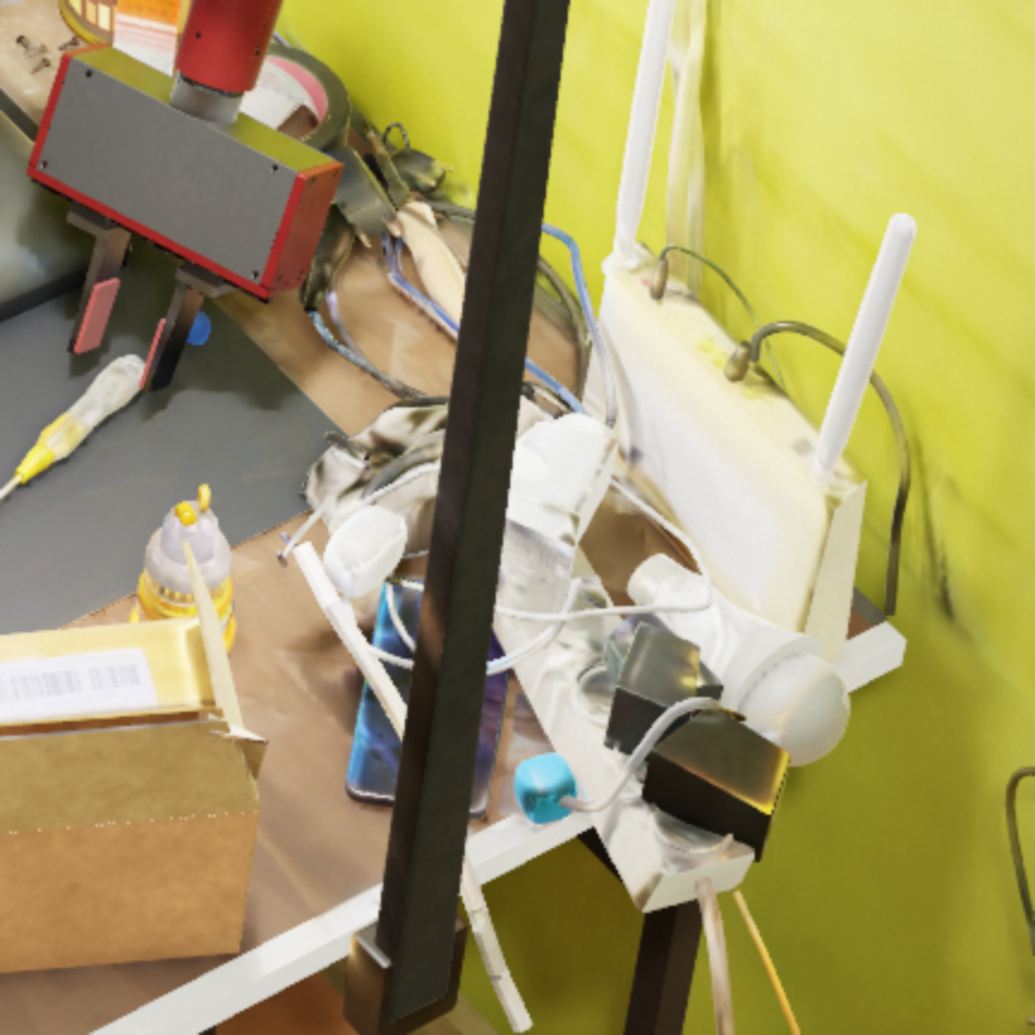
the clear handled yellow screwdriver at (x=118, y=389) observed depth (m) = 3.04
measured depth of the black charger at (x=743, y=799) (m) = 2.80
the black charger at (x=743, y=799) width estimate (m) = 0.07
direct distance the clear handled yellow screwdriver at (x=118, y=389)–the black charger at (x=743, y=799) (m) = 0.45
